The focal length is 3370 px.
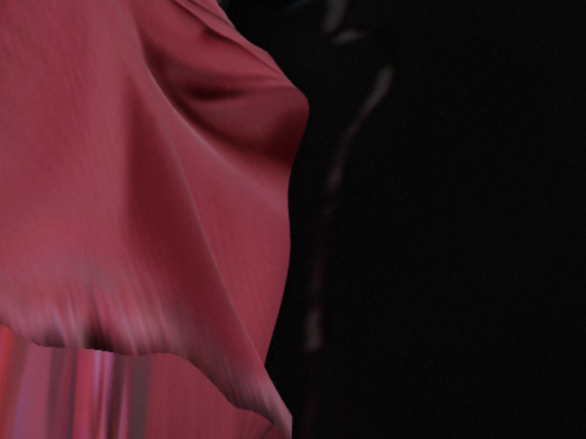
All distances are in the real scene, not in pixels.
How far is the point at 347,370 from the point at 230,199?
0.245 ft

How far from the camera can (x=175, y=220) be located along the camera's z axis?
86.1 cm

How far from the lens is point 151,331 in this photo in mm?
834

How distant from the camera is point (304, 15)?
3.496 ft

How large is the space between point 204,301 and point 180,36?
18.0 cm

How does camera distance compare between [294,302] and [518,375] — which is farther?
[294,302]

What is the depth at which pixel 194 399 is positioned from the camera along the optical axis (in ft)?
2.771

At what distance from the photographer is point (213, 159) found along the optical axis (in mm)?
963

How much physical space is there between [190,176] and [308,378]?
71mm

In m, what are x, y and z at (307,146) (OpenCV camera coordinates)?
(0.004, -0.022, 1.002)

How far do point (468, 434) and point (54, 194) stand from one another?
0.401ft

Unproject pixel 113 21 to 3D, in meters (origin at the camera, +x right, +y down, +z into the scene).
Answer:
(-0.046, -0.051, 0.867)

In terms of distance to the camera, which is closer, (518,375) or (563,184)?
(518,375)

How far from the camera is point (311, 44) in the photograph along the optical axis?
1.048 meters

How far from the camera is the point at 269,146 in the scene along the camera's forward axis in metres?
1.001

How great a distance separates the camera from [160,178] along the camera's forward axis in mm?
861

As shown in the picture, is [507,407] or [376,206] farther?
[376,206]

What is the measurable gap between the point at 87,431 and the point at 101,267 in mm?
42

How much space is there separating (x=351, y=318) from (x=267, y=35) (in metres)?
0.170

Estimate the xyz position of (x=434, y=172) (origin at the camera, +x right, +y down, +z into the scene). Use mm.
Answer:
(40, -13, 957)

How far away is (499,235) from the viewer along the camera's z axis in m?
0.917
